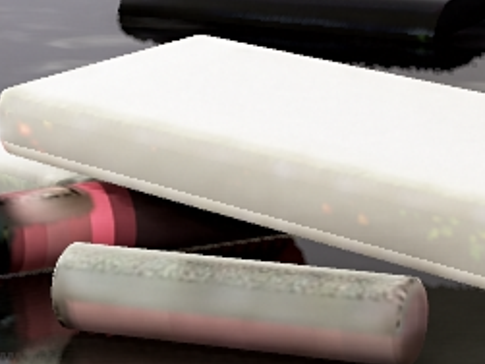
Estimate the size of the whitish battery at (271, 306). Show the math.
Real size ≈ 4.4 cm
Edges: (52, 281), (426, 324)
Size in pixels = √((426 − 52)² + (324 − 281)²) = 376 px
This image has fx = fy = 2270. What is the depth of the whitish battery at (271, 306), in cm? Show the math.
Distance = focal length × real size ÷ size in pixels = 2270 × 4.4 ÷ 376 = 26.6 cm
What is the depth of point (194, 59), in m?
0.315
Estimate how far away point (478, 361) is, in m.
0.259
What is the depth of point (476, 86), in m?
0.403
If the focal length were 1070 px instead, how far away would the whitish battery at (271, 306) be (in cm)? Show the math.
Distance = focal length × real size ÷ size in pixels = 1070 × 4.4 ÷ 376 = 12.5 cm
